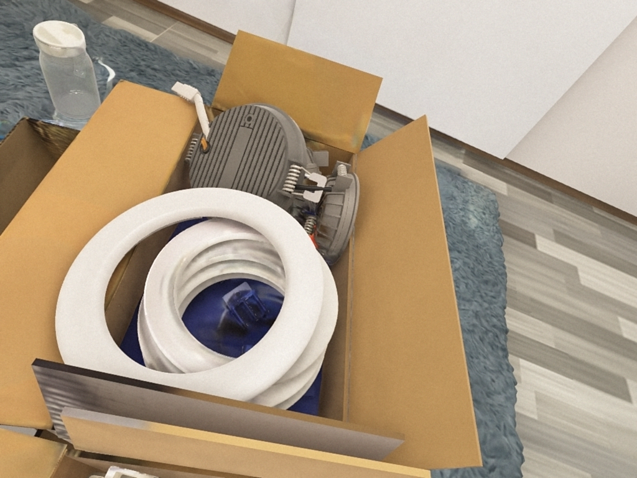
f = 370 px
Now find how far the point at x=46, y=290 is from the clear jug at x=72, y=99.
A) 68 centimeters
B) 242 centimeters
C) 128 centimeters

A

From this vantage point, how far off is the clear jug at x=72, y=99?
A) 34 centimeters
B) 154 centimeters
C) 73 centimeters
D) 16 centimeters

C

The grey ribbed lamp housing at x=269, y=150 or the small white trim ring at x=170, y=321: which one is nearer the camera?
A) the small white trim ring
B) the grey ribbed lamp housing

A

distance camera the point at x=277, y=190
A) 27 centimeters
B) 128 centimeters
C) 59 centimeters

A

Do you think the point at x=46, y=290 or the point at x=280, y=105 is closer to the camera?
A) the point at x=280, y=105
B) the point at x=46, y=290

B

